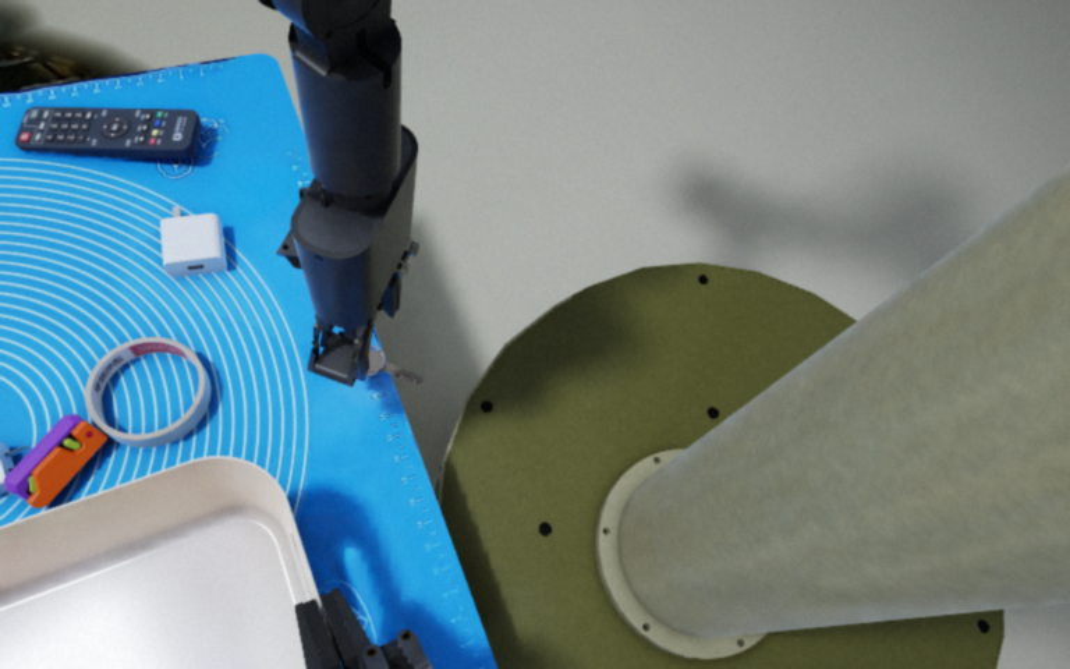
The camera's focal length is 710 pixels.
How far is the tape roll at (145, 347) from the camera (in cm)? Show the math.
True span ≈ 8.8 cm
Opposite edges: (123, 344), (172, 441)
Apparent span = √((172 - 123)² + (441 - 344)²) = 109 px
Distance = focal length × true span / apparent span = 710 × 8.8 / 109 = 57.3 cm
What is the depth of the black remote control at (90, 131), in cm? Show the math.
True span ≈ 16.0 cm
Opposite edges: (18, 130), (200, 134)
Apparent span = √((200 - 18)² + (134 - 130)²) = 182 px
Distance = focal length × true span / apparent span = 710 × 16.0 / 182 = 62.4 cm
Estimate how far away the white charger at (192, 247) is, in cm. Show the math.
True span ≈ 5.1 cm
Opposite edges: (189, 216), (196, 274)
Apparent span = √((196 - 189)² + (274 - 216)²) = 58 px
Distance = focal length × true span / apparent span = 710 × 5.1 / 58 = 62.4 cm
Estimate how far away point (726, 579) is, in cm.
47.3
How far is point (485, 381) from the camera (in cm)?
71.6
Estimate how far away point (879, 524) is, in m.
0.32
